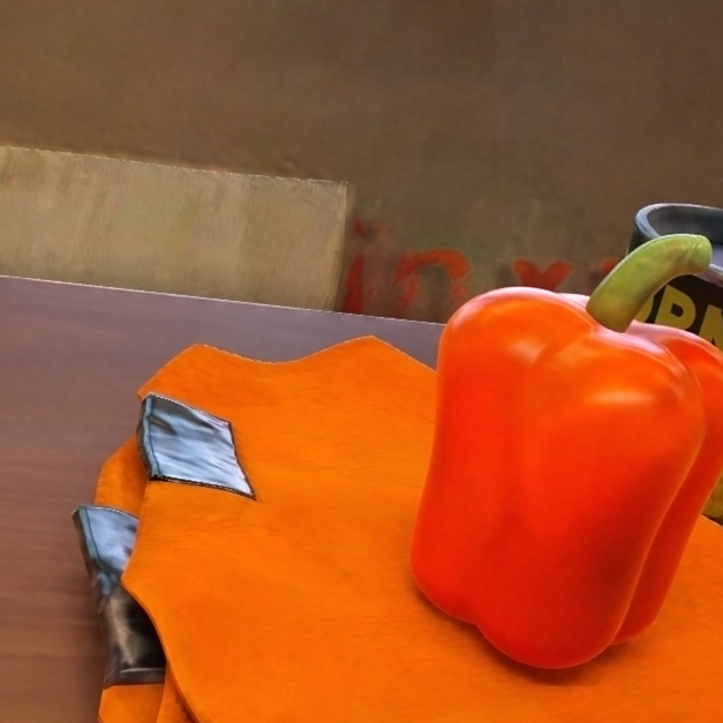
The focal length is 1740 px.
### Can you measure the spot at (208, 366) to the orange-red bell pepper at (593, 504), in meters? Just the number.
0.115

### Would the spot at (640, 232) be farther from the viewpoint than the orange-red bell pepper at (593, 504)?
Yes

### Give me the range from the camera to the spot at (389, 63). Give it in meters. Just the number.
0.477

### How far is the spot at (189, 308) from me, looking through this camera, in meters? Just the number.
0.441

